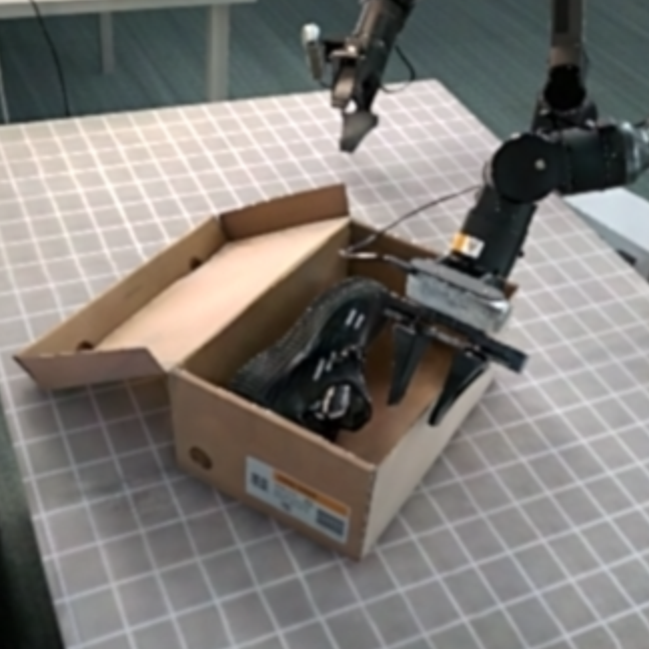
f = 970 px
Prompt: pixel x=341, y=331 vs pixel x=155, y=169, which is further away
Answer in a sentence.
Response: That's pixel x=155, y=169.

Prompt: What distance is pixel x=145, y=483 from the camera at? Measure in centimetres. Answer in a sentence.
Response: The camera is 93.0 centimeters from pixel x=145, y=483.

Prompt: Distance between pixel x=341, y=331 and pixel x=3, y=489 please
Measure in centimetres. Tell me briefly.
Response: roughly 111.5 centimeters

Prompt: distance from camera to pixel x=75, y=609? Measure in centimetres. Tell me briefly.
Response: Looks like 82.1 centimeters.

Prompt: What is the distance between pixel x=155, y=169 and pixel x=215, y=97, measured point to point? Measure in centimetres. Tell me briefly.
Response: 75.0 centimeters or so.

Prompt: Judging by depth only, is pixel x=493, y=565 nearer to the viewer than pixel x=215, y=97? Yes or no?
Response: yes

